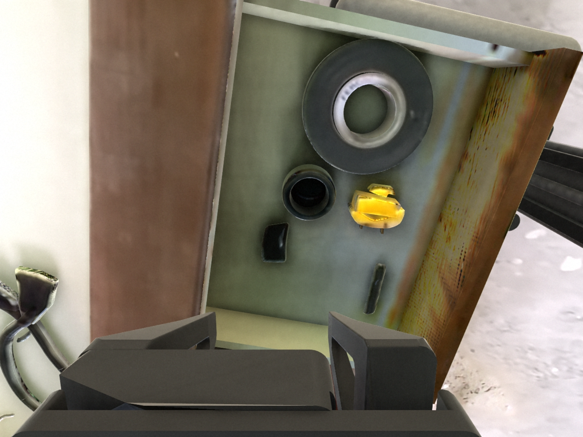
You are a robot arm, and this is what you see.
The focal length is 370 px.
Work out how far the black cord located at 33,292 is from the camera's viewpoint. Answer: 8.3 in.
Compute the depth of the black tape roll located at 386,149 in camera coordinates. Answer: 8.8 in.
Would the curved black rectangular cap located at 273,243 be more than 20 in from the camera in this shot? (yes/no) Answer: No.
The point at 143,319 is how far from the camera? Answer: 8.6 in.
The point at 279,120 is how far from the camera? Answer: 9.3 in.
